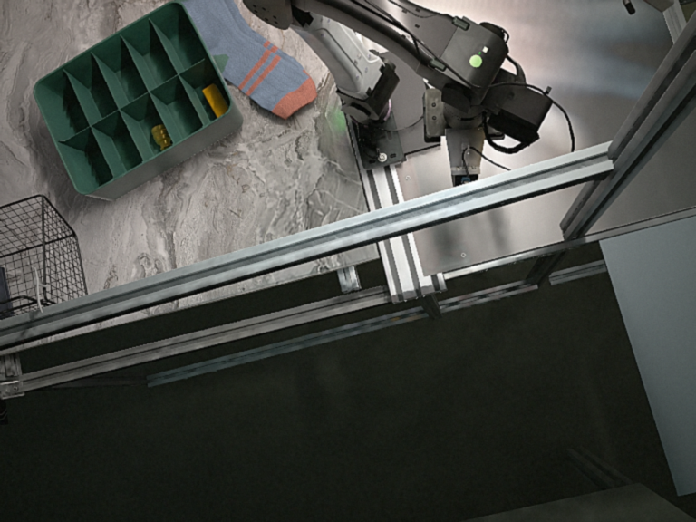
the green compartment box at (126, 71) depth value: 130 centimetres.
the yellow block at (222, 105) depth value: 123 centimetres.
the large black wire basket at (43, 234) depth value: 88 centimetres.
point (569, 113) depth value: 116 centimetres.
